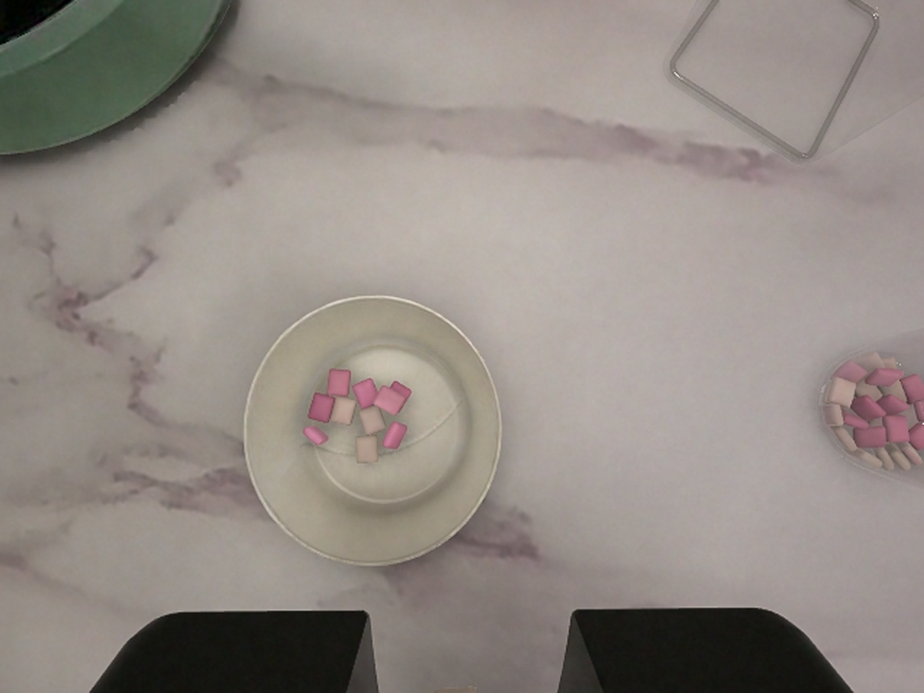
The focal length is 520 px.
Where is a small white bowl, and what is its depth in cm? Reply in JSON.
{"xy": [331, 497], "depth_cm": 27.5}
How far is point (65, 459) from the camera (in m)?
0.28
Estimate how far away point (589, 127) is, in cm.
31.0
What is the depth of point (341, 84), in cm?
31.0
